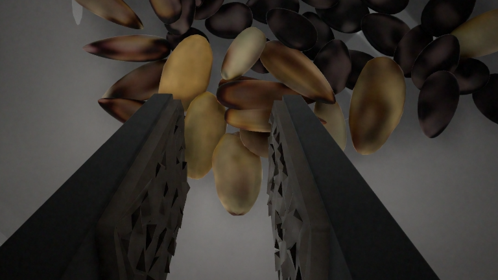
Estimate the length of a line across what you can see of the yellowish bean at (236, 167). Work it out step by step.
Actual size ≈ 2.2 cm
Opposite edges: (231, 133), (245, 214)
Size in the image = sqrt((245 - 231)^2 + (214 - 133)^2) = 82 px
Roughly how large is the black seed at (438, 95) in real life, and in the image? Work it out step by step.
Actual size ≈ 1.7 cm
Opposite edges: (428, 138), (445, 70)
Size in the image = sqrt((445 - 428)^2 + (138 - 70)^2) = 70 px
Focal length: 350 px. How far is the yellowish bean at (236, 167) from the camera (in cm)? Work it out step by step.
Distance from the camera = focal length * actual size / size in the image = 350 * 2.2 / 82 = 9.4 cm
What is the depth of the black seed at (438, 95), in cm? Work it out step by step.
Distance from the camera = focal length * actual size / size in the image = 350 * 1.7 / 70 = 8.5 cm
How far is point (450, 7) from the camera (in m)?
0.09
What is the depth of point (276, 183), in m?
0.06
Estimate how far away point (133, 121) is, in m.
0.06
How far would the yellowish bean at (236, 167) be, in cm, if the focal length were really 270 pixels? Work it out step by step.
Distance from the camera = focal length * actual size / size in the image = 270 * 2.2 / 82 = 7.2 cm
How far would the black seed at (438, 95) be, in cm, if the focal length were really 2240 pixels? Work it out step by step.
Distance from the camera = focal length * actual size / size in the image = 2240 * 1.7 / 70 = 54.4 cm
